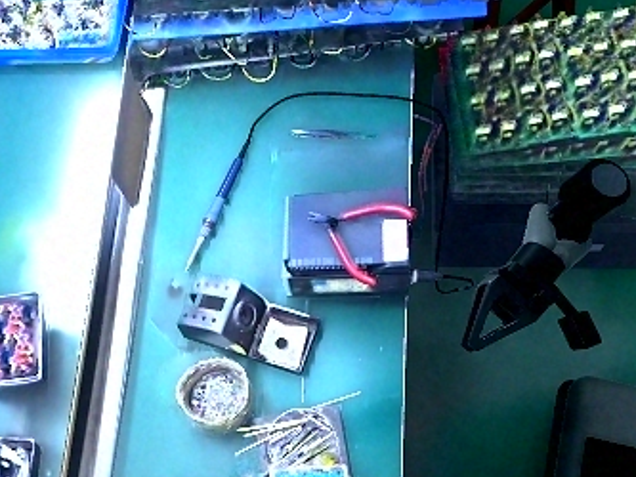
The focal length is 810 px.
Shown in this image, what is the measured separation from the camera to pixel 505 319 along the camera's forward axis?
1.03 metres

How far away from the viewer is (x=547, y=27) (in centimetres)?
177.5

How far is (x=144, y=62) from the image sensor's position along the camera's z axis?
1.36 m

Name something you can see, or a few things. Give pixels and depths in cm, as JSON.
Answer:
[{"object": "soldering station", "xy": [310, 248], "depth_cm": 111.3}, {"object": "soldering iron holder", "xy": [232, 327], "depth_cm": 110.4}]

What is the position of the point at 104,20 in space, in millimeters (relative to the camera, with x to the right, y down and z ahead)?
(-339, -344, 1265)

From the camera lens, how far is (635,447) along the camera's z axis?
165.4 cm

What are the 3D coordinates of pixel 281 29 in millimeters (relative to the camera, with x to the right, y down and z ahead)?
(-62, -323, 1288)

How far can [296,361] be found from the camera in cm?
113.5

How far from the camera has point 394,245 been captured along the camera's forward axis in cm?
110.8

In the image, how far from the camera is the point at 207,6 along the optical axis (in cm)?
127.8

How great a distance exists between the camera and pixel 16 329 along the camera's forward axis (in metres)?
1.04
